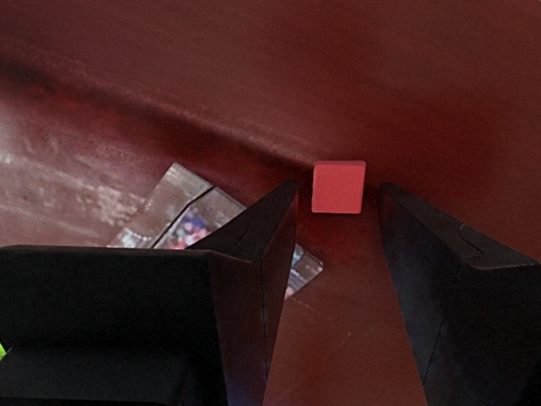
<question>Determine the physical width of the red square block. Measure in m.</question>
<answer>0.016 metres or so.</answer>
